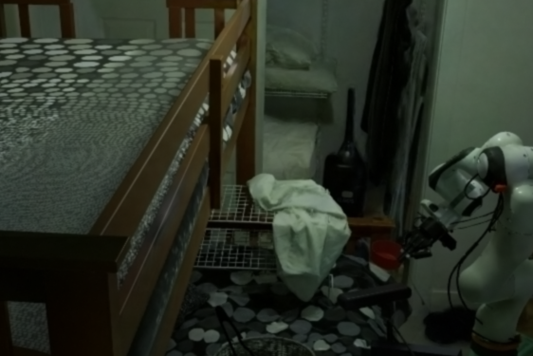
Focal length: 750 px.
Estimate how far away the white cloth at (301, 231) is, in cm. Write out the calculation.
True span ≈ 27.1 cm
Endpoints: (271, 242), (346, 216)
Span in pixels = √((346 - 271)² + (242 - 216)²) = 79 px
Distance from the camera = focal length × true span / span in pixels = 750 × 27.1 / 79 = 257.3 cm
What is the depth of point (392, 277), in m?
3.061
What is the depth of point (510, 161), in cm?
192.6
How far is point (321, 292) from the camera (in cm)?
275.3
